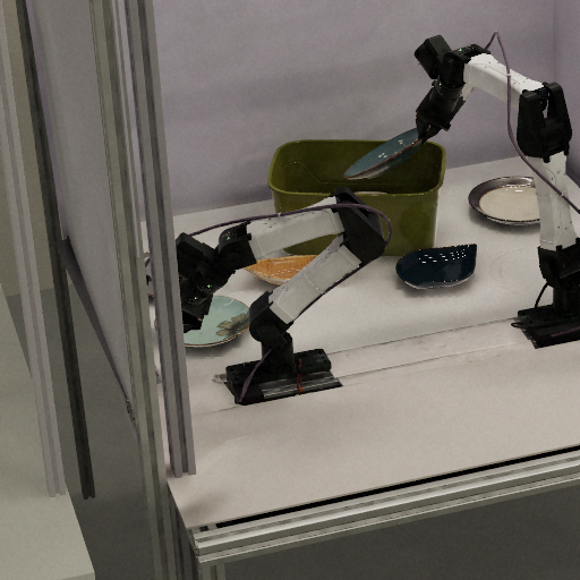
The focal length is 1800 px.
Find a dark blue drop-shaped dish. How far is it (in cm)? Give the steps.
Location: (421, 261)
Endpoints: (396, 272), (475, 263)
Span in pixels = √((475 − 396)² + (272 − 263)²) = 80 px
Real span ≈ 17.3 cm
Distance from the camera = focal length × real span ÷ span in pixels = 1800 × 17.3 ÷ 80 = 389.2 cm
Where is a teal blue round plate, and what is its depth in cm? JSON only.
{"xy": [397, 153], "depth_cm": 395.4}
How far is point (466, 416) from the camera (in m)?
3.375
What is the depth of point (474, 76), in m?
3.610
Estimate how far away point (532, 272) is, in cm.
385.6
